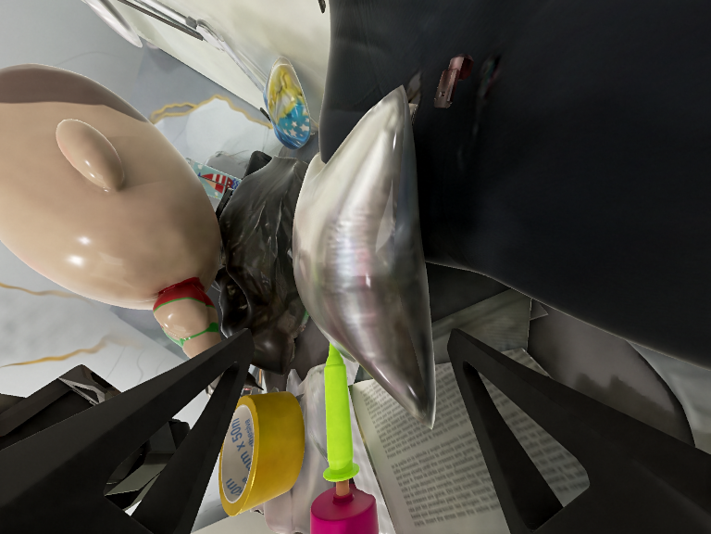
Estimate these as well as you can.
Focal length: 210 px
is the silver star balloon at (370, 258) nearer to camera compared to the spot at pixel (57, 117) yep
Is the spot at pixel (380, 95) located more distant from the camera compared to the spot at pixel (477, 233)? yep
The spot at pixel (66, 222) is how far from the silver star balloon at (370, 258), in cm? The 3D distance between the silver star balloon at (370, 258) and the spot at pixel (66, 222) comes to 31.2 cm.
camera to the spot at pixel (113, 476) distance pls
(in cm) The z-distance from the camera to the spot at pixel (113, 476) is 35.4 cm.
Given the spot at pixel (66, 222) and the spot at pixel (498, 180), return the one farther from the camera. For the spot at pixel (66, 222) versus the spot at pixel (498, 180), the deeper object is the spot at pixel (66, 222).
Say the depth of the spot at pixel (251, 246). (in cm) The spot at pixel (251, 246) sits 37.1 cm from the camera.
